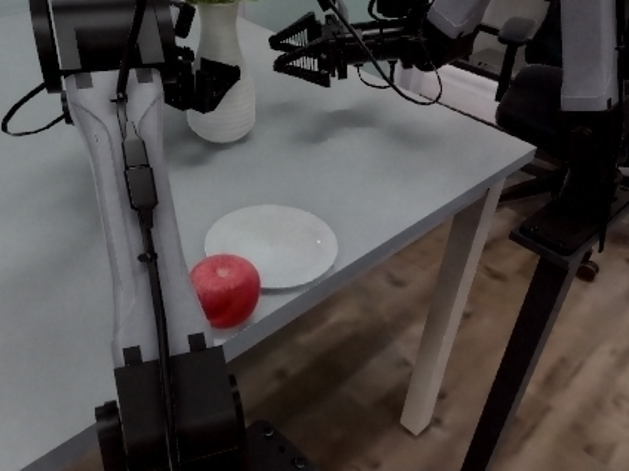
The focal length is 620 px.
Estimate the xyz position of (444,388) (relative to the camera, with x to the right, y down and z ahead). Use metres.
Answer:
(0.320, 0.379, 1.520)

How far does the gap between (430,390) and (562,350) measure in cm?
54.8

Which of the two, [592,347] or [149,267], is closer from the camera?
[149,267]

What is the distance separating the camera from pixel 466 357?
1.61m

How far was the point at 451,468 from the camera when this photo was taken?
1342 mm

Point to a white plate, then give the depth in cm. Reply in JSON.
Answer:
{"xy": [294, 237], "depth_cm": 74.4}

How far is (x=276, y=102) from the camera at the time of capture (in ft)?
3.41

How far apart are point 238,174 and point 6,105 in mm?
414

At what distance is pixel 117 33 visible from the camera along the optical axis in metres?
0.41

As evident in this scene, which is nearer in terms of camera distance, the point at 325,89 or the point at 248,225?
the point at 248,225

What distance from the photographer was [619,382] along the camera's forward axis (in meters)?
1.58

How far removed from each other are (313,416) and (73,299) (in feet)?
2.94

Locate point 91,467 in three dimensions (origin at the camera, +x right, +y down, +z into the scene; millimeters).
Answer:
(-468, 487, 1284)

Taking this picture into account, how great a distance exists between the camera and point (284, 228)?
757mm

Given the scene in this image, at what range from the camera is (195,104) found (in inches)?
31.39

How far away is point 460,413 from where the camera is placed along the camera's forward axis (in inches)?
57.56

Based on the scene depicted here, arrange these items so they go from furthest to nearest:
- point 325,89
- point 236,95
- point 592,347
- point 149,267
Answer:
point 592,347, point 325,89, point 236,95, point 149,267

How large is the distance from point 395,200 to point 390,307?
95.3cm
